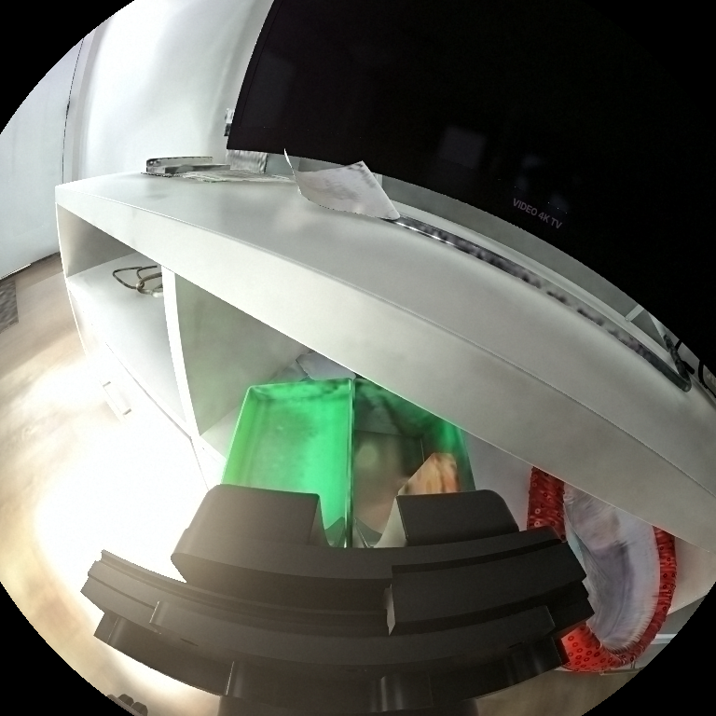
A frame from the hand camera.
How far is the drawer at pixel (152, 415) from where the picture was taken (millimetres)?

313 millimeters.

what depth is the thin curved sheet at pixel (314, 186) at
Use millimetres.

255 millimeters.

What depth does the camera see the point at (394, 138) at (millimetres)?

272 millimeters.

Tell me the distance from the viewpoint to the point at (604, 542). Use millimetres.

193 millimeters.

Say the depth of the point at (382, 431). Use millimetres.

251 millimeters.

Let me know the depth of the point at (654, 468). Use millimetres.

69 millimeters.

